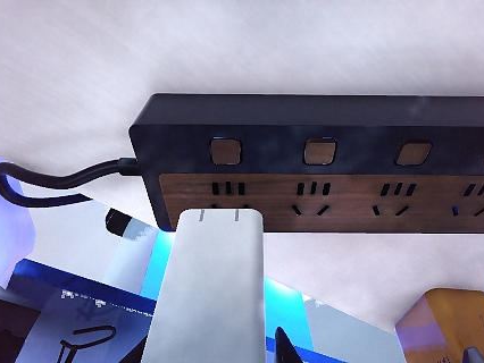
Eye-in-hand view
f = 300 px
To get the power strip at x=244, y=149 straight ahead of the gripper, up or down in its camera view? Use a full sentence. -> In my own camera frame, to point at the power strip at x=244, y=149 I have to go up.
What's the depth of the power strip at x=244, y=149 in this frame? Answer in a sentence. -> The distance between the camera and the power strip at x=244, y=149 comes out to 13.1 cm.
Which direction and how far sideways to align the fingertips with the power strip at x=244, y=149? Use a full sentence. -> The sideways correction needed to align the end effector with the power strip at x=244, y=149 is 0.8 cm to the right.
